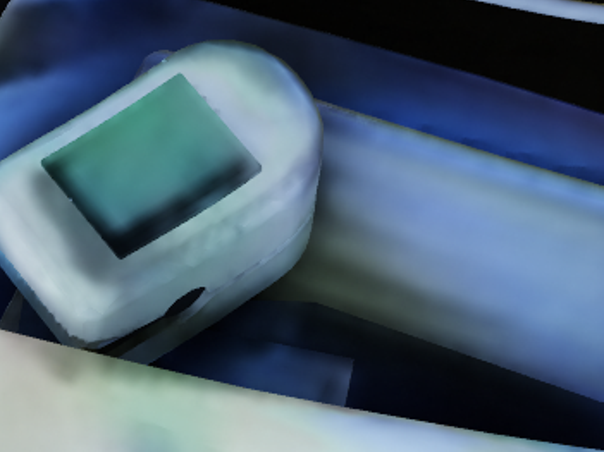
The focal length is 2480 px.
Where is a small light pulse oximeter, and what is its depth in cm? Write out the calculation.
Position in the image: (162, 183)
Endpoints: (22, 294), (318, 111)
Span in pixels = sqrt((318 - 22)**2 + (294 - 111)**2) = 348 px
Actual span ~ 6.1 cm
Distance = focal length * actual span / span in pixels = 2480 * 6.1 / 348 = 43.5 cm
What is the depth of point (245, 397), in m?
0.402
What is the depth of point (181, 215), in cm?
41.3
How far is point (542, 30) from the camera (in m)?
0.522
